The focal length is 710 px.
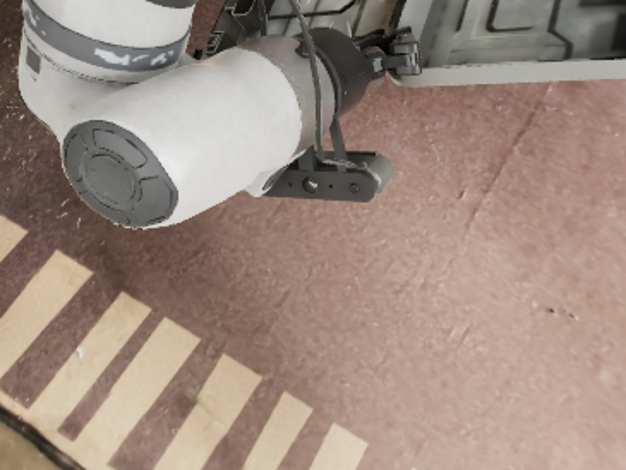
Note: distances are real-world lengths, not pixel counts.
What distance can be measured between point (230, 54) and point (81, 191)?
135 mm

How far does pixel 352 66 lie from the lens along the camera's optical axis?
0.540 meters

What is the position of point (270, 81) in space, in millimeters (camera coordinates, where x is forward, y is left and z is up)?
(463, 27, 101)

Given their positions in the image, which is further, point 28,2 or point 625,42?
point 625,42

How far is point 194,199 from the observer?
41.5cm

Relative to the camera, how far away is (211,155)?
0.411 m

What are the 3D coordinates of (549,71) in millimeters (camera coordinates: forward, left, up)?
(568, -196, 136)

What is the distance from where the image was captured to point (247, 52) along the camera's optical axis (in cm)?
47.4

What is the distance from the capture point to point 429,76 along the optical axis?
2.059 feet

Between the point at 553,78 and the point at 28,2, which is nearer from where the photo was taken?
the point at 28,2

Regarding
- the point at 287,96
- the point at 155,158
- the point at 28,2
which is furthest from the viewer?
the point at 287,96

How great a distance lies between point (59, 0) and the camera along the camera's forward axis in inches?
16.09

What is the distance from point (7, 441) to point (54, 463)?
0.181ft

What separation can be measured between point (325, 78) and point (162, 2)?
0.133 meters

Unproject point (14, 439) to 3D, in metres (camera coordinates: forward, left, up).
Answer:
(0.759, 0.300, -0.206)

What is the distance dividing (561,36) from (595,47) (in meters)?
0.034

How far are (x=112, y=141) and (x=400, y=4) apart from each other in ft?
1.277

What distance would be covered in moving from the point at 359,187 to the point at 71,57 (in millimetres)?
225

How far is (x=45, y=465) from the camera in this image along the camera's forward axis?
2.450 feet

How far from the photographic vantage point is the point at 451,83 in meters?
0.627

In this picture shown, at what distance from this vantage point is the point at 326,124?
51.5 cm

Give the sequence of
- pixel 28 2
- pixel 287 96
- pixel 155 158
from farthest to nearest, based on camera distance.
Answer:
pixel 287 96 > pixel 28 2 > pixel 155 158

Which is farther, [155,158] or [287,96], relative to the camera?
[287,96]
